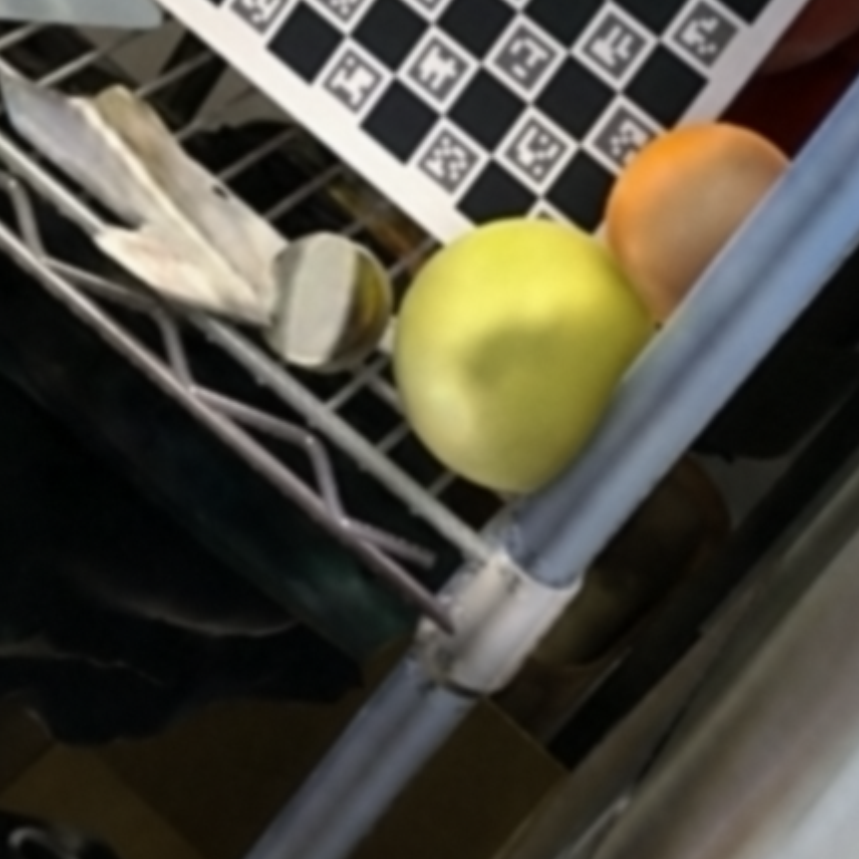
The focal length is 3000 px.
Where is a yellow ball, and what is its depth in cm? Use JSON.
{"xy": [535, 321], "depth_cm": 85.6}
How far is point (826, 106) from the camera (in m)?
0.960
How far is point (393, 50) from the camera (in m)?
0.928
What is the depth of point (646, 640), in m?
1.823
